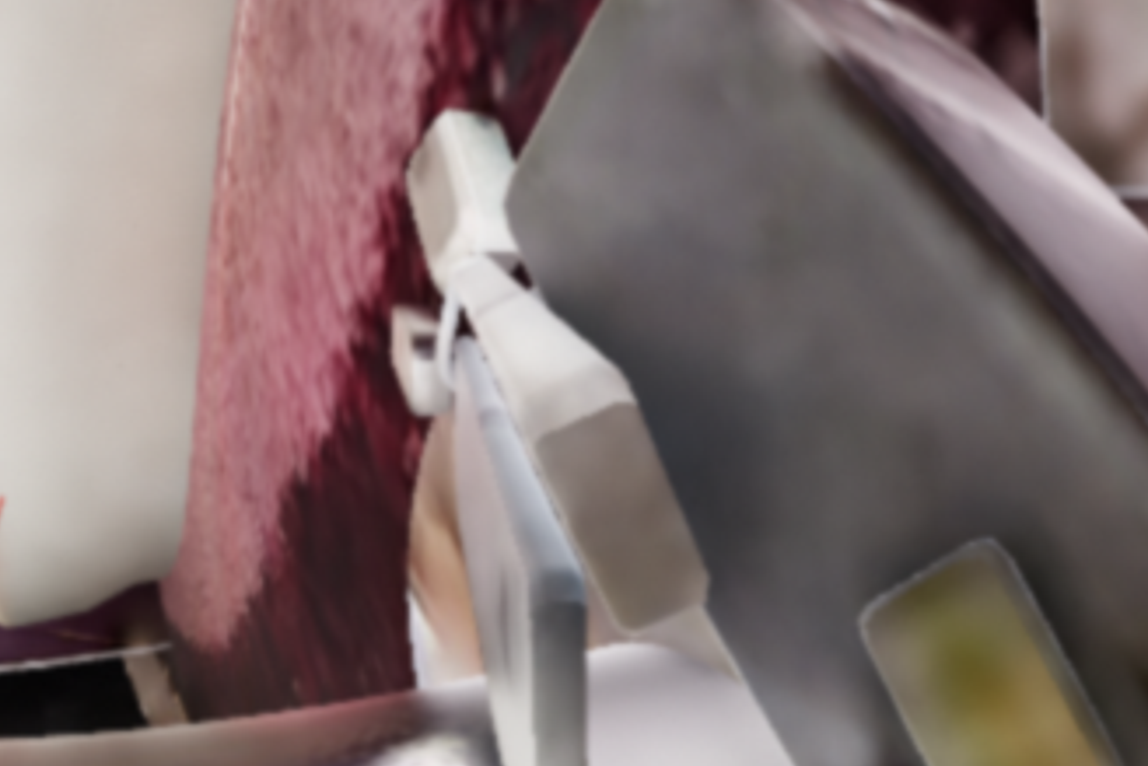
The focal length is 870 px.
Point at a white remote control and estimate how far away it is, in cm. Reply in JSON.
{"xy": [568, 400], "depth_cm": 10.2}
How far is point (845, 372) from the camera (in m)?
0.120
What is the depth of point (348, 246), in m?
0.464
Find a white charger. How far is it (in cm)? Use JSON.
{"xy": [414, 330], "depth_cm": 34.3}
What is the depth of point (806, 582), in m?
0.123
